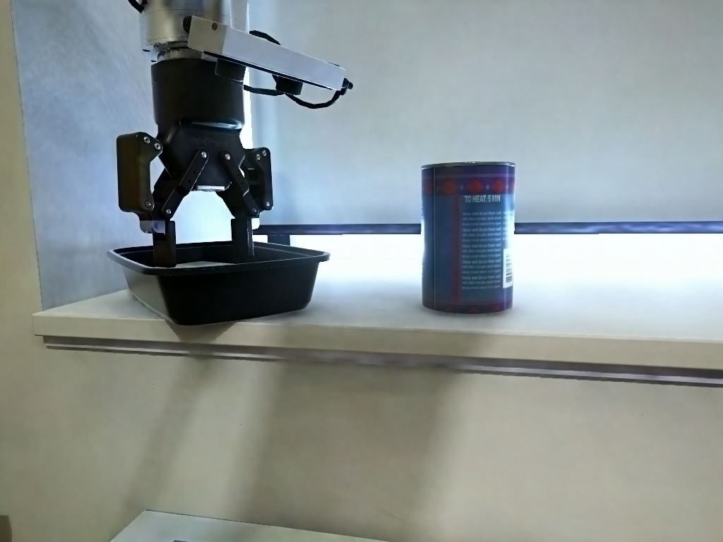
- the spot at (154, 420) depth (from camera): 0.449m
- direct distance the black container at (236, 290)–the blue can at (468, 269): 0.172m
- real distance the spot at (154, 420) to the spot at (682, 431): 0.395m
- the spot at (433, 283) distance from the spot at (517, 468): 0.147m
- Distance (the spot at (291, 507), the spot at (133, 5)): 0.414m
